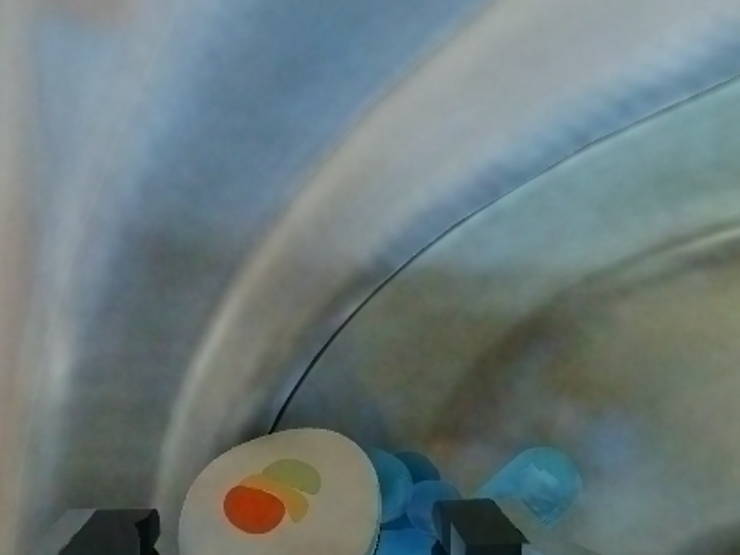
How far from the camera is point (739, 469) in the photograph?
0.123 m

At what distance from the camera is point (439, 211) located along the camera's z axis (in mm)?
66

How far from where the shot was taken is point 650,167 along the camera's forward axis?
2.99 inches

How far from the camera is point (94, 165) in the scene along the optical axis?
58 millimetres

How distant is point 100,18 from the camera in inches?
2.19

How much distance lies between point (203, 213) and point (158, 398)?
0.042m

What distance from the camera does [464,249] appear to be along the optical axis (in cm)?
8.3

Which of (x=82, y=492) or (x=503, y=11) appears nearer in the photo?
(x=503, y=11)

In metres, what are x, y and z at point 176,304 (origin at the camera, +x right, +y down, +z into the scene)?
(-0.033, 0.005, 0.078)

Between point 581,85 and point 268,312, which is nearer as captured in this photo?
point 581,85

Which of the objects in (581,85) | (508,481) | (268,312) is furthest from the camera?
(508,481)

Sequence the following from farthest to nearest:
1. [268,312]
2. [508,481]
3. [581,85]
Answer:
[508,481]
[268,312]
[581,85]

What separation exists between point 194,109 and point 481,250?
53 mm

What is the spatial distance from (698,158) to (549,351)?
0.272ft

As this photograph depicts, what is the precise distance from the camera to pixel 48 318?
6.9cm

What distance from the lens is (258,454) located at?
0.272ft

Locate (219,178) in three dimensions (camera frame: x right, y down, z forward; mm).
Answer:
(-21, -13, 65)

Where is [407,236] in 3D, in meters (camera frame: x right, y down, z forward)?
(0.005, -0.005, 0.069)

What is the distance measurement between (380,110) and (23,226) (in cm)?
5.9

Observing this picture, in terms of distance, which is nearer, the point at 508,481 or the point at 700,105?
the point at 700,105

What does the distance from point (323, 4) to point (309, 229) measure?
30 millimetres

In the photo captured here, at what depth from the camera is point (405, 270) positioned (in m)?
0.081

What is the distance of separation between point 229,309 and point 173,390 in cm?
2.3
